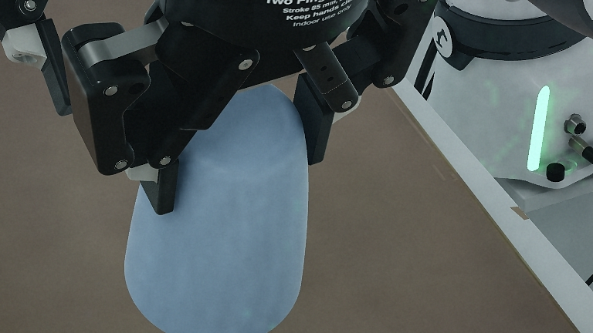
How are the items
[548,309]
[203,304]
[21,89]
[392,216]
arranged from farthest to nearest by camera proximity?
[21,89], [392,216], [548,309], [203,304]

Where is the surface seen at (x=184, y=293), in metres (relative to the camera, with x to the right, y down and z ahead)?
(-0.046, 0.052, 0.706)

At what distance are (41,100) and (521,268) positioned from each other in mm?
406

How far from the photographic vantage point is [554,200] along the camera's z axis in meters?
1.396

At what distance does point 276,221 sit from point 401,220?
1.660ft

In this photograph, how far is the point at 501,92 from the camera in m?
1.355

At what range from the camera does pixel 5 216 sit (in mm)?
1191

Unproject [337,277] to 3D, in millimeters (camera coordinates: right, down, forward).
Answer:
(27, 74, 1129)

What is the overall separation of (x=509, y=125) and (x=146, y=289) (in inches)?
27.15

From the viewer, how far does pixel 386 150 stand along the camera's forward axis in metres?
1.249

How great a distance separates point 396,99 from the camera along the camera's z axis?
51.35 inches

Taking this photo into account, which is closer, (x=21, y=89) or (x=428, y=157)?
(x=428, y=157)

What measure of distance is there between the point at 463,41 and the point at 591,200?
212mm

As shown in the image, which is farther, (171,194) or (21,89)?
(21,89)

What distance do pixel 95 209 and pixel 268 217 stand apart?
1.763 feet

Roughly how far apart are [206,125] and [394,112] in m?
0.677

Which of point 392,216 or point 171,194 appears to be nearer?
point 171,194

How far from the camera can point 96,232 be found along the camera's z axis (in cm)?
117.5

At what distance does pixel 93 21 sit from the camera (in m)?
1.410

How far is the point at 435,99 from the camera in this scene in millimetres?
1412

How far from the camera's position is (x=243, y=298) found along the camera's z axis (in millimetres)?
708

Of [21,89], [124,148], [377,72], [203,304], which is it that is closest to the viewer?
[124,148]

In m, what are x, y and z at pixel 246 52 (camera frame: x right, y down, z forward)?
(-0.017, -0.040, 0.598)
